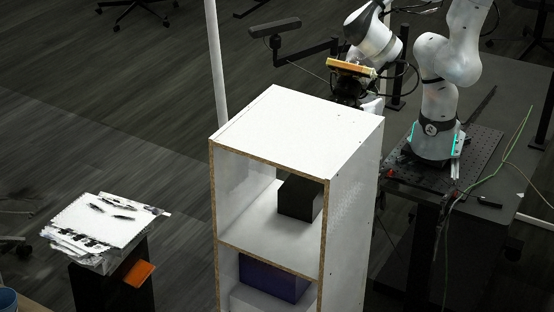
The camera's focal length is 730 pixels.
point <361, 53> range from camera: 204 centimeters.
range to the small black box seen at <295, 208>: 188 centimeters.
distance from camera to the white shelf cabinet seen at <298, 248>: 181 centimeters.
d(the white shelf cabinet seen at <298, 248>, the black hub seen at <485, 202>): 77 centimeters.
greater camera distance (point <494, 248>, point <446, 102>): Point <494, 248>.
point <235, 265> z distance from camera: 198 centimeters.
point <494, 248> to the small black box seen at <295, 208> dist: 157 centimeters.
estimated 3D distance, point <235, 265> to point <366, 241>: 36 centimeters.
